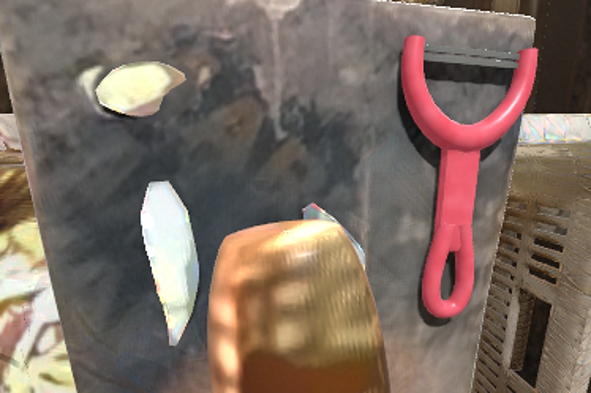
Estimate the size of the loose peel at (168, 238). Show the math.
Physical size ≈ 6.5 cm
Endpoints: (156, 181), (187, 321)
Size in the image = sqrt((187 - 156)^2 + (321 - 181)^2) = 143 px
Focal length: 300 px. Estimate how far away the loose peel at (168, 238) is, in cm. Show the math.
Distance from the camera = focal length * physical size / size in the image = 300 * 6.5 / 143 = 13.6 cm
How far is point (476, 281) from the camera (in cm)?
17.4
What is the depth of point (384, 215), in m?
0.152
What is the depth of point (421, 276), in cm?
16.5
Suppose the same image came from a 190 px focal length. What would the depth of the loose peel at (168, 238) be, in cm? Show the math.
Distance from the camera = focal length * physical size / size in the image = 190 * 6.5 / 143 = 8.6 cm
